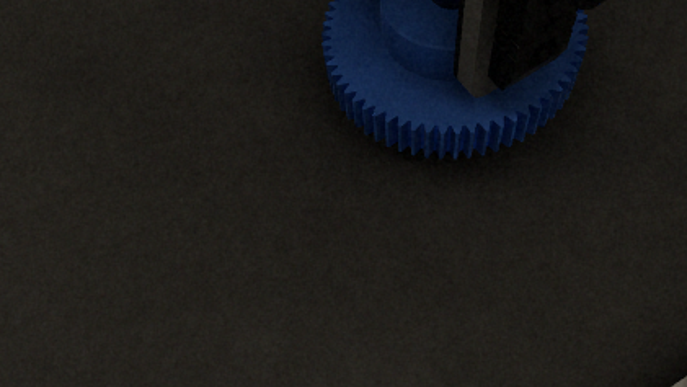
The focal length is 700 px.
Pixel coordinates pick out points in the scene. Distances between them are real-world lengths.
Question: what is distance between the point at (661, 330) and the point at (381, 169)
Answer: 7.5 centimetres.

Question: Distance of the point at (191, 35) from the lens?
Answer: 20.7 centimetres.

Question: Camera distance of the point at (381, 169)?
Answer: 17.8 centimetres.

